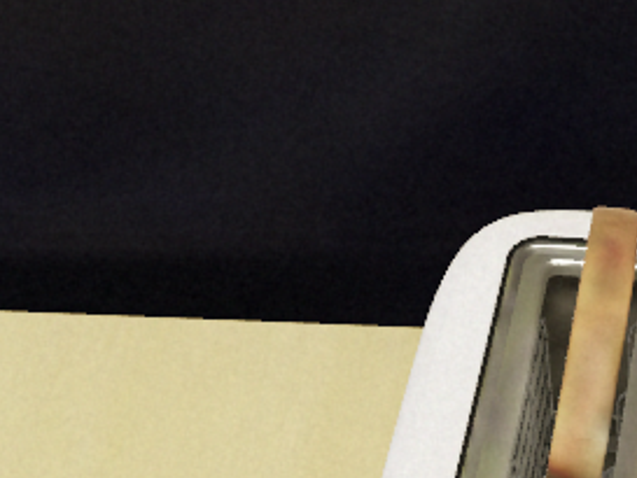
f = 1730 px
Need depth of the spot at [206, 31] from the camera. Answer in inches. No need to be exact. 31
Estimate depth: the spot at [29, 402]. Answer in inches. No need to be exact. 29
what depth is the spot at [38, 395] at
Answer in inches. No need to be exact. 29
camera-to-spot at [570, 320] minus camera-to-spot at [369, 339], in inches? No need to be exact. -7
